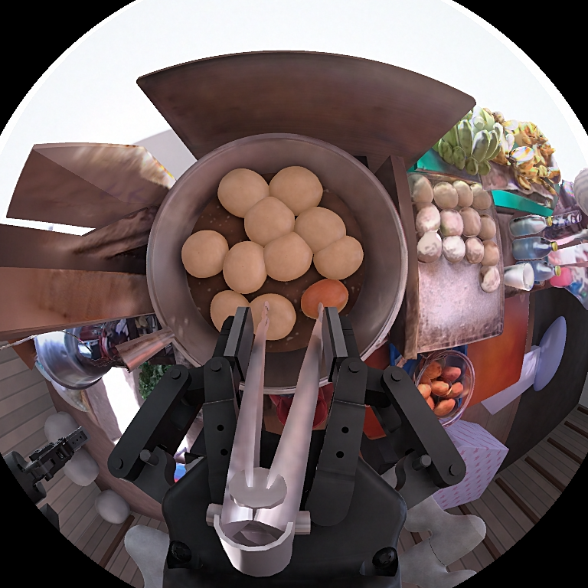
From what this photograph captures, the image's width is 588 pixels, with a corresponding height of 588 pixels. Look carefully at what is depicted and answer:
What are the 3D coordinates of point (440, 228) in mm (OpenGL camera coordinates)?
(352, 157, -460)

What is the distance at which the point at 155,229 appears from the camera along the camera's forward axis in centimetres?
29.1

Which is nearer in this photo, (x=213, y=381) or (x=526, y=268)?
(x=213, y=381)

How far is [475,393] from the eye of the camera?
63.1 cm

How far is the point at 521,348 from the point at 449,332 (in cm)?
61.8

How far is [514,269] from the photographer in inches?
17.16

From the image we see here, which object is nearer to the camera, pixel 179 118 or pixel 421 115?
pixel 421 115

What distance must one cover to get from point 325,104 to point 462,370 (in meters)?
0.755

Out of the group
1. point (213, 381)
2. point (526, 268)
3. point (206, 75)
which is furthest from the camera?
point (526, 268)

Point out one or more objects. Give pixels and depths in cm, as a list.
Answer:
- brown panel [113,170]: 19.6 cm
- dough ball [300,188]: 31.2 cm

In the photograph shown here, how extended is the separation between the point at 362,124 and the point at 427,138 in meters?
0.122

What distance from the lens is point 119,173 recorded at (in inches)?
8.27

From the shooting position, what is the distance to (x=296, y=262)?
1.049ft

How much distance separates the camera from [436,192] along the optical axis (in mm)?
448

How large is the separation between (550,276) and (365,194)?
25.18 inches

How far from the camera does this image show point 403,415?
73mm

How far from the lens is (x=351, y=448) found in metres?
0.060

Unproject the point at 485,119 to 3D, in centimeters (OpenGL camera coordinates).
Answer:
(41.4, 37.6, -26.7)
